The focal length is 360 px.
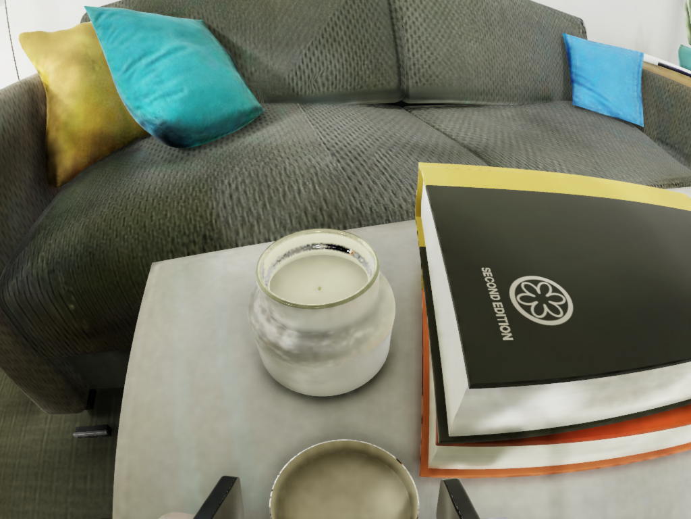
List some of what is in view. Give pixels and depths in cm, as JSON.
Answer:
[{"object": "blue cushion", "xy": [596, 89], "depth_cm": 79.5}, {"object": "candle container", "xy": [325, 343], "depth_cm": 15.6}, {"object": "black book", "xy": [590, 299], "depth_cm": 11.2}, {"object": "teal cushion", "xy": [203, 90], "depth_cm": 47.8}]

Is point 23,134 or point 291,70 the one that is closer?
point 23,134

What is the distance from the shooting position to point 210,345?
209 mm

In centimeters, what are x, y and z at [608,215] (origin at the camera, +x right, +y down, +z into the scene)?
(14.6, -2.4, 15.9)

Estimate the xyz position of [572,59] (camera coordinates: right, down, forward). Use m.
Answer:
(0.716, -0.631, 0.837)

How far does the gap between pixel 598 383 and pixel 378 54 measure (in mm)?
846

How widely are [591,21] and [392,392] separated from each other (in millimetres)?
1702

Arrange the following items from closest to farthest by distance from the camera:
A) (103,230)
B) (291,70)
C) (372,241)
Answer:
(372,241)
(103,230)
(291,70)

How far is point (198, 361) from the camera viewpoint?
19.9cm

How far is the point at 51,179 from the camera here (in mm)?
494

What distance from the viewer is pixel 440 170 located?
7.98 inches

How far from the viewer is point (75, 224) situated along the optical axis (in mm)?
368

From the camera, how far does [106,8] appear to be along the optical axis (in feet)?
1.265

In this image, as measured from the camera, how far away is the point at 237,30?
65.8 centimetres

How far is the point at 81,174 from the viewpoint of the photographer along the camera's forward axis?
1.667ft

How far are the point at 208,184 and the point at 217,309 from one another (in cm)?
24.0

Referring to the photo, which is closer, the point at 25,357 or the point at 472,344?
the point at 472,344

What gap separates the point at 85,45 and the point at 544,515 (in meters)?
0.912
